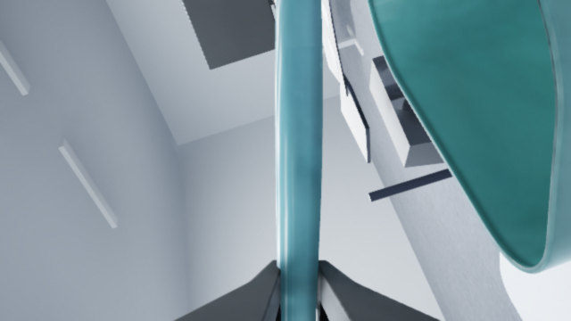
* **the teal plastic lid @ x=298, y=296 distance to camera:** 0.168 meters
* **the surface at x=445, y=53 vs the surface at x=304, y=121 nearer camera:** The surface at x=304, y=121
* **viewer distance to the surface at x=516, y=157:** 0.317 meters
* **the surface at x=348, y=285 distance from viewpoint:** 0.145 meters
* **estimated depth of the surface at x=542, y=170:** 0.305 meters
